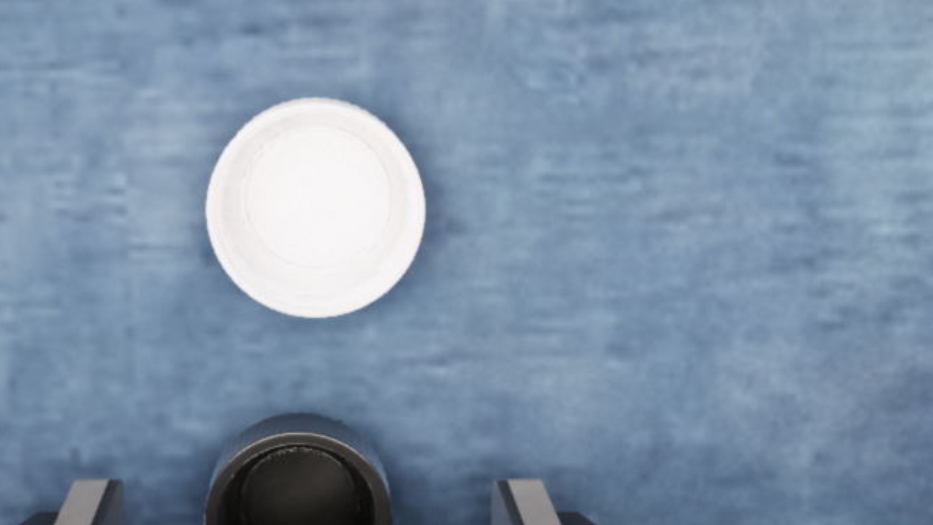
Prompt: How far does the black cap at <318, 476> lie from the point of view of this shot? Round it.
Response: approximately 22 centimetres

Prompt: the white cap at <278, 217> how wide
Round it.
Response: approximately 3 centimetres

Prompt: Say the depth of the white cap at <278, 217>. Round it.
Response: approximately 22 centimetres

